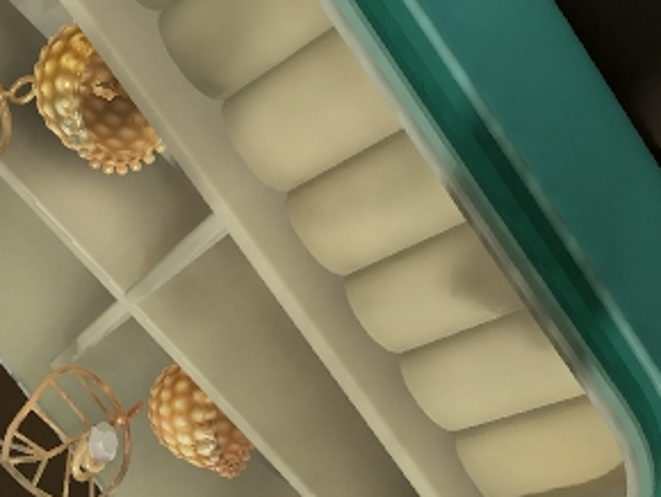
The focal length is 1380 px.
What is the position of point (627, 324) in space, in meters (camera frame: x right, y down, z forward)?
(0.029, 0.007, 0.134)

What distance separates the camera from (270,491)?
212 millimetres

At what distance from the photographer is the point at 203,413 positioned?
186mm

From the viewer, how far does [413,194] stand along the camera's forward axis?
0.143 m

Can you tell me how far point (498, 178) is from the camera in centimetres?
13.2

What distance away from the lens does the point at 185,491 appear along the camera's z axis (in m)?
0.206

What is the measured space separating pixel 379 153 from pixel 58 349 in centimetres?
7.5

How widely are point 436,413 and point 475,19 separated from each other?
0.159 feet

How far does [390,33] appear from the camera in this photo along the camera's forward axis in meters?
0.129

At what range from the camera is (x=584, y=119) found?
141 mm

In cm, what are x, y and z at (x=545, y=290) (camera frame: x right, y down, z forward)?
(2.1, 0.4, 13.1)

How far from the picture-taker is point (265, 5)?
0.141m

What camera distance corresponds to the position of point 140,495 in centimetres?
20.1

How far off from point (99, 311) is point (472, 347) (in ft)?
0.245

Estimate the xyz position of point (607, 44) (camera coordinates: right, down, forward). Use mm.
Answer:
(29, -21, 147)
